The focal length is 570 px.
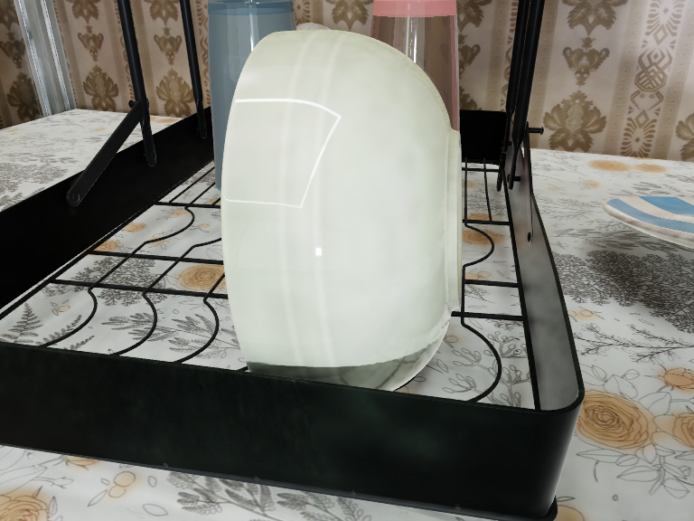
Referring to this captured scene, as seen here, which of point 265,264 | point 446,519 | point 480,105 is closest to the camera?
point 265,264

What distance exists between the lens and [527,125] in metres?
0.373

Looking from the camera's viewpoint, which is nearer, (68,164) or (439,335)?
(439,335)

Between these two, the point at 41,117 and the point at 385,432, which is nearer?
the point at 385,432

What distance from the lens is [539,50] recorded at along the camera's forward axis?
65.6 cm

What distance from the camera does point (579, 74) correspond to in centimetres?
65.1

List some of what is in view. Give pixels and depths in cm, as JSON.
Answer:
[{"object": "black dish rack", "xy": [286, 437], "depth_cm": 19.3}, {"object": "light green bowl", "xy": [372, 125], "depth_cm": 17.7}]

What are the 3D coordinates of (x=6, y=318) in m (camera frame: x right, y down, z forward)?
(-0.209, 0.036, 0.351)

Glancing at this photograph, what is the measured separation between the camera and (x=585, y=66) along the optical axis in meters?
0.646

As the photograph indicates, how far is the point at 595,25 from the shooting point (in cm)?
62.6

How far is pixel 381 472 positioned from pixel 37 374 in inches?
4.91

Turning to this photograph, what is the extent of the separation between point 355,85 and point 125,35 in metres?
0.278

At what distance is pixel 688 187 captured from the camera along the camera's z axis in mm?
539

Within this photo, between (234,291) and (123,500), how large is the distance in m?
0.115

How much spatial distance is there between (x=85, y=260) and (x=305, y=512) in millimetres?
283

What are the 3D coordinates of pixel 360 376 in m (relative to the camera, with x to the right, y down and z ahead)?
(0.004, 0.040, 0.196)

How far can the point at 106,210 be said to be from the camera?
39.4 centimetres

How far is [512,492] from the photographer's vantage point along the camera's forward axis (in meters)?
0.186
